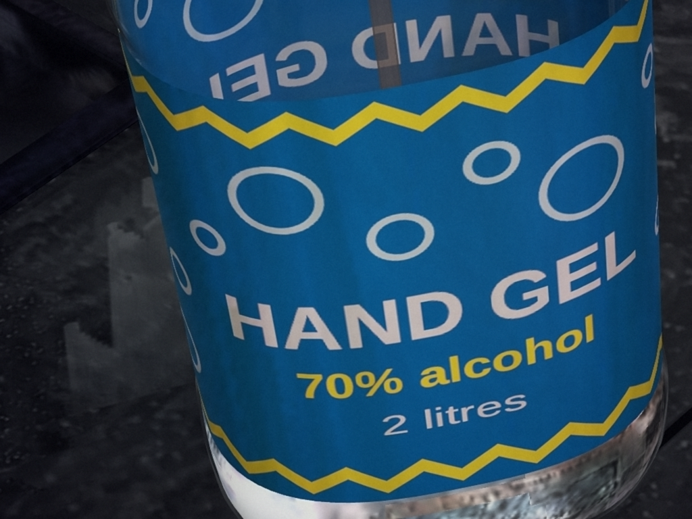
Question: Estimate the depth separation of the surface at (57, 392) relative to the surface at (236, 293). Tell me briefly.
Answer: 132 millimeters more distance.

Question: Which of the surface at (57, 232) and the surface at (434, 272) is at the greater distance from the camera? Tell me briefly.
Answer: The surface at (57, 232) is the more distant one.

Question: distance camera the surface at (373, 399)
Tell me briefly.
Answer: About 530 millimeters.

Question: The surface at (548, 249) is how far from the camera? Tell me briefly.
Answer: That's 509 millimeters.

Question: depth from camera for the surface at (409, 363)
Tell me briefly.
Answer: Approximately 523 millimeters.

Question: How far apart are the surface at (434, 272) and the surface at (409, 363) in real space, point to point? Tell me briefly.
Answer: Straight line: 27 millimeters.

